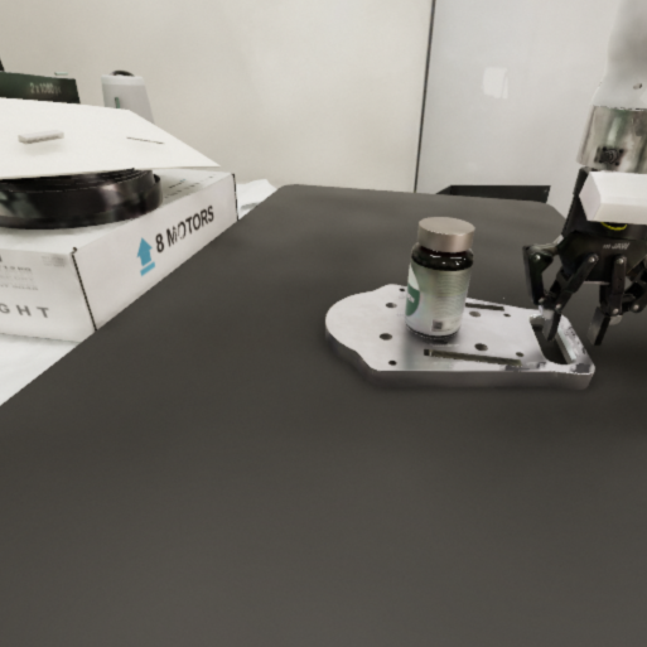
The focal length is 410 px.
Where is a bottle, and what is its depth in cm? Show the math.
Location: (435, 276)
Endpoints: (407, 288), (466, 295)
Apparent size = √((466 − 407)² + (295 − 288)²) = 59 px
Real size ≈ 6.1 cm
Distance = focal length × real size ÷ apparent size = 410 × 6.1 ÷ 59 = 42.4 cm
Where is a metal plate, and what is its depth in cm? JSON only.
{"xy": [513, 346], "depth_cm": 43.1}
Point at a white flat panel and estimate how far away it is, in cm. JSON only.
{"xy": [6, 122], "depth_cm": 49.5}
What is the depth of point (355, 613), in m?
0.23
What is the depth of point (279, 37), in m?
1.52
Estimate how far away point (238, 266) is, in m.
0.62
